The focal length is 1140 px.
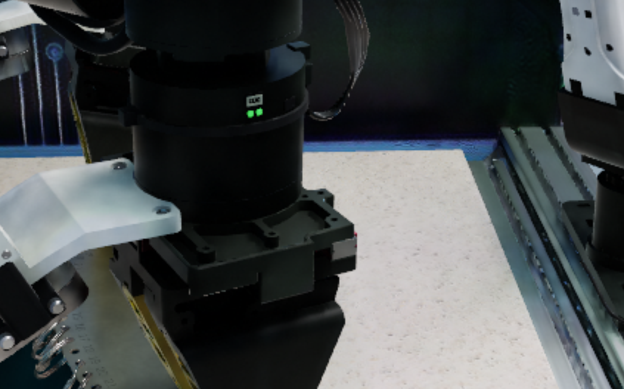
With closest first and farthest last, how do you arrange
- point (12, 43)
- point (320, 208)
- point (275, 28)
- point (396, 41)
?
point (275, 28)
point (320, 208)
point (12, 43)
point (396, 41)

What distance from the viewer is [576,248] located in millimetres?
916

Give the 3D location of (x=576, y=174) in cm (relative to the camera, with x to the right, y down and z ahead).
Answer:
(24.1, -1.8, 105.8)

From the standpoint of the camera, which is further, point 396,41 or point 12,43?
point 396,41

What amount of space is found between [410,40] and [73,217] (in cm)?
80.2

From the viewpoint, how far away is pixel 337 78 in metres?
1.138

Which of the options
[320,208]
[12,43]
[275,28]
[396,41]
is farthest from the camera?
[396,41]

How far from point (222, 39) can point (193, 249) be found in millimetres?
66

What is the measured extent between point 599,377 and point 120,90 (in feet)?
1.274

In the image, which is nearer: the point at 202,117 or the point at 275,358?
the point at 202,117

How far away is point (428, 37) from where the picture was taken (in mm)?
1123

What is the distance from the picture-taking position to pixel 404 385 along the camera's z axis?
0.708 meters

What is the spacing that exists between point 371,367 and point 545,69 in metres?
0.509

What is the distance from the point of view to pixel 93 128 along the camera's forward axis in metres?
0.523

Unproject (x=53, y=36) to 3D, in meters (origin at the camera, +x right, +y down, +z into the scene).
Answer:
(-0.254, -0.156, 1.116)

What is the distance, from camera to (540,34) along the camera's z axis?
1.124 metres

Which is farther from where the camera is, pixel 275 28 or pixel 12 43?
pixel 12 43

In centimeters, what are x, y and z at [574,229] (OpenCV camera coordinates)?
(20.3, 2.7, 89.7)

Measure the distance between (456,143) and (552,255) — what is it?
10.32 inches

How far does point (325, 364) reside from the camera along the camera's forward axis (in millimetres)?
395

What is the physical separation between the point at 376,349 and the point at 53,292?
42.8 cm

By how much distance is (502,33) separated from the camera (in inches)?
44.21

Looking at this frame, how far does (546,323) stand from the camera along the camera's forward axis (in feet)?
2.680
